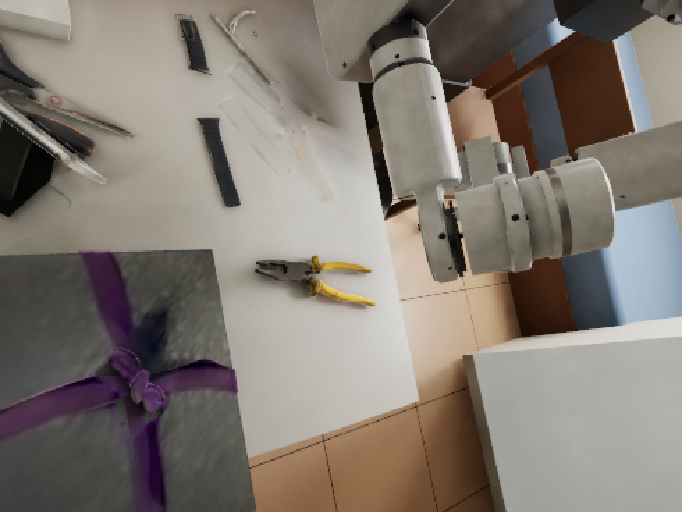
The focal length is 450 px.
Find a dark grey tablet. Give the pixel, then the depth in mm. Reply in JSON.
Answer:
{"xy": [27, 131], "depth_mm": 358}

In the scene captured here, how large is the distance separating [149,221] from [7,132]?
0.181 meters

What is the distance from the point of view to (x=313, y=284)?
68.7 cm

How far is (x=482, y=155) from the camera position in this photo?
0.595m

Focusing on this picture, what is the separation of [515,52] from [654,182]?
1.878m

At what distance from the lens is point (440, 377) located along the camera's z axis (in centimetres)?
180.4

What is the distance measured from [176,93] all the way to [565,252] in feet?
1.869

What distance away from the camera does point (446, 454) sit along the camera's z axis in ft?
5.651

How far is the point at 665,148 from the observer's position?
0.527 m

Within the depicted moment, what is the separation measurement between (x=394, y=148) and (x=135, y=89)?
17.64 inches

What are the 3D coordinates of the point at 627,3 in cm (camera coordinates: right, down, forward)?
(43.1, -37.6, 69.0)

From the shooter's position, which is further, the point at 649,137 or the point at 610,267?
the point at 610,267

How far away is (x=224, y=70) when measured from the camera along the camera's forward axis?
720mm

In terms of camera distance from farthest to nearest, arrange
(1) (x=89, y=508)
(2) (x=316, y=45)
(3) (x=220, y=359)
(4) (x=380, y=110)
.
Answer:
(2) (x=316, y=45) > (3) (x=220, y=359) > (1) (x=89, y=508) > (4) (x=380, y=110)

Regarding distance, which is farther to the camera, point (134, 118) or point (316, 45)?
point (316, 45)

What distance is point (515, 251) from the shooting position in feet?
1.011

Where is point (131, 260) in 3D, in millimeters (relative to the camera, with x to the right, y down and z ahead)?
(-220, 7, 490)

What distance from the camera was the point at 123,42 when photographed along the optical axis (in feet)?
2.114

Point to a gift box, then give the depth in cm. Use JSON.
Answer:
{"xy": [68, 359], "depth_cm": 43.9}
